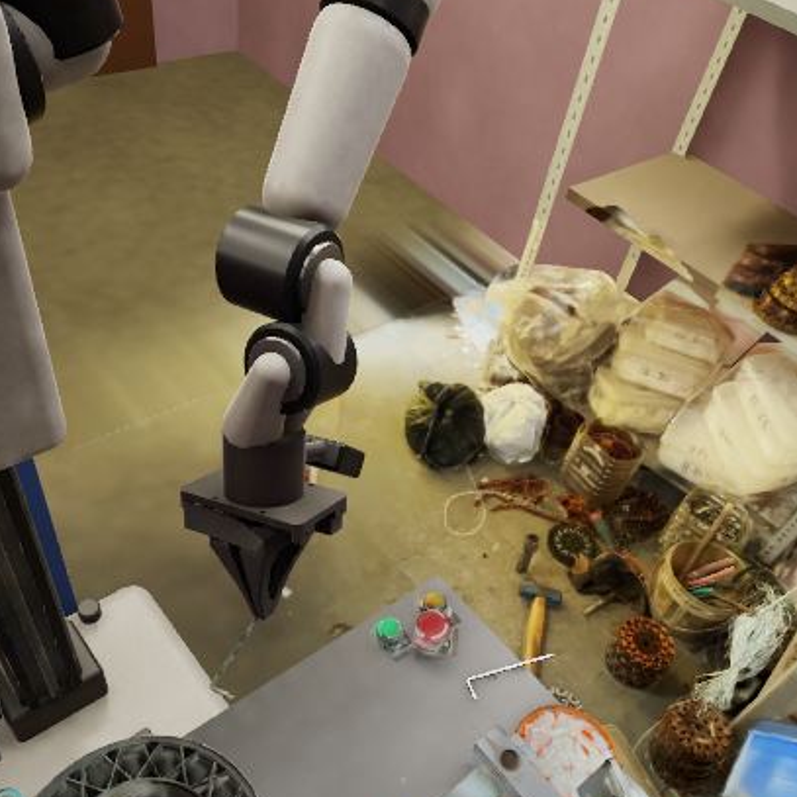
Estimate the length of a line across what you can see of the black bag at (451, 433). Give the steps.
Real span ≈ 22.2 cm
Edge pixels: (451, 384), (451, 467)
Span in the image = 467 − 384 = 83 px
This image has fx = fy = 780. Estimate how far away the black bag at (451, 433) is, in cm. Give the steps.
Depth = focal length × real span ÷ span in the image = 780 × 22.2 ÷ 83 = 208.6 cm
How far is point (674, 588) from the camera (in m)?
1.766
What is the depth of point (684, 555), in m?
1.857
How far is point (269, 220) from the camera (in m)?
0.464
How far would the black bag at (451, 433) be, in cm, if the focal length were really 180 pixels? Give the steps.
Depth = focal length × real span ÷ span in the image = 180 × 22.2 ÷ 83 = 48.1 cm
